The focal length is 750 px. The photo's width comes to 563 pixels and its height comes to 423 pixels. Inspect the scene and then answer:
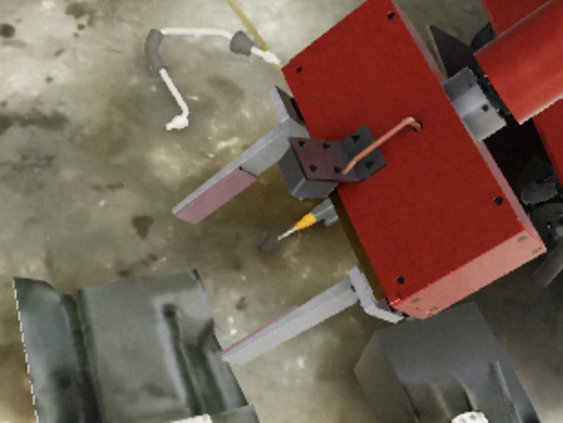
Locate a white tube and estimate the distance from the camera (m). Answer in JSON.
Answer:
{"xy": [236, 46], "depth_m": 1.138}

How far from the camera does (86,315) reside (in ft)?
2.583

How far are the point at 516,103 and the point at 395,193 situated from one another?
0.238 ft

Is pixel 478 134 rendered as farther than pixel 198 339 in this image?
No

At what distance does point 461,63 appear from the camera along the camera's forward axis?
105.8 cm

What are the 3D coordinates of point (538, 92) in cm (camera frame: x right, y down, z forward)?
(12.5, -5.7, 37.0)

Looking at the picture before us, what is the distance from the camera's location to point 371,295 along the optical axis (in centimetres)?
37.8

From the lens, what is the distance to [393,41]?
408 millimetres

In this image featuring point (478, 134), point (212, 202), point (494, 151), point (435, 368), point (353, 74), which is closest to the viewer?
point (478, 134)

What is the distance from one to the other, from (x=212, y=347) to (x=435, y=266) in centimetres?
50.1

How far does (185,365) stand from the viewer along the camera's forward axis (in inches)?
30.75

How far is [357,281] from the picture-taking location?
1.259 feet

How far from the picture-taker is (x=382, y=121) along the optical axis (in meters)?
0.398

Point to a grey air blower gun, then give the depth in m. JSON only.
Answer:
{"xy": [322, 209], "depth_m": 1.018}

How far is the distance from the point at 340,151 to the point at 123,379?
447 millimetres

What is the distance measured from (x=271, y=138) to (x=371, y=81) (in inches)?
2.88

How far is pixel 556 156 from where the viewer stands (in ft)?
2.621

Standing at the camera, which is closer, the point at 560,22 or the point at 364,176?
the point at 560,22

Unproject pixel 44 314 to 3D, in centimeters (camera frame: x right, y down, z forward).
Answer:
(-25.2, 10.9, 79.5)
